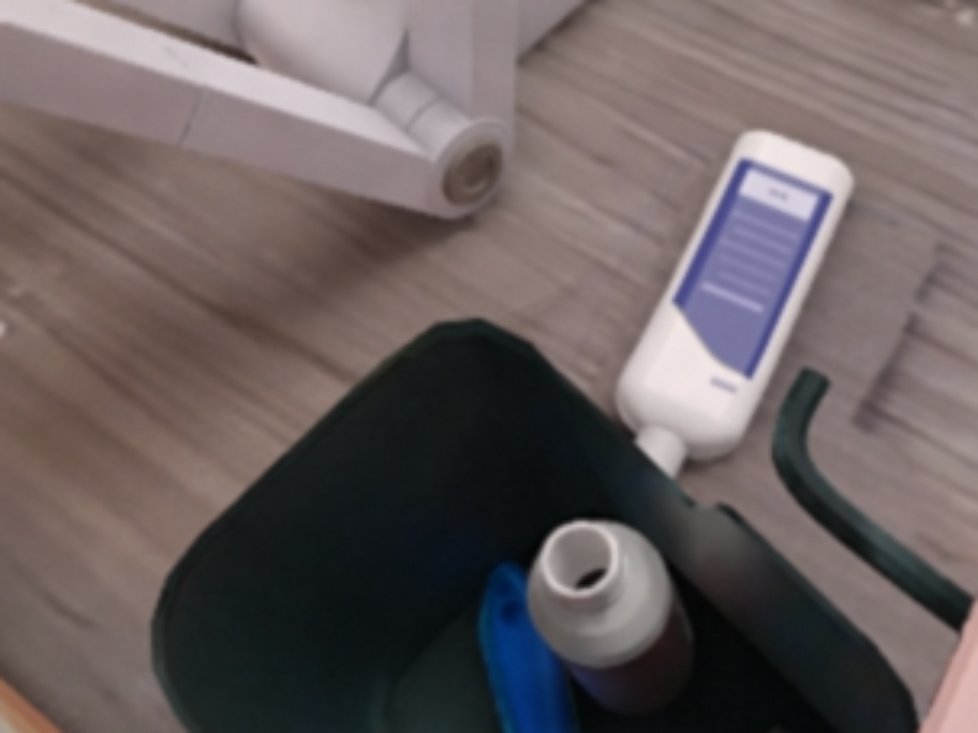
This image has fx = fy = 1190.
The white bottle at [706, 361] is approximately 4.6 cm in width.
